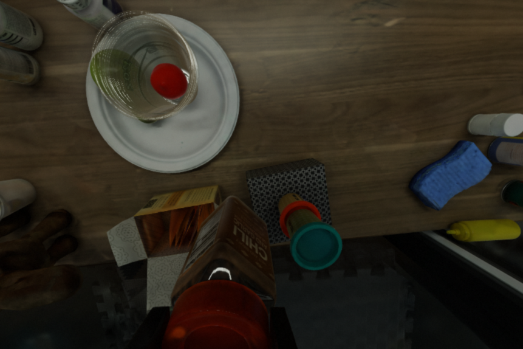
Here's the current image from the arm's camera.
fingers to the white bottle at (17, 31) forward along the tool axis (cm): 18.9
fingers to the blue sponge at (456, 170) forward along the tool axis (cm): 25.9
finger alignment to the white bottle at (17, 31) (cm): left 27.9 and up 24.0
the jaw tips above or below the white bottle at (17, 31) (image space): below
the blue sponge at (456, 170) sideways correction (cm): right 35.2
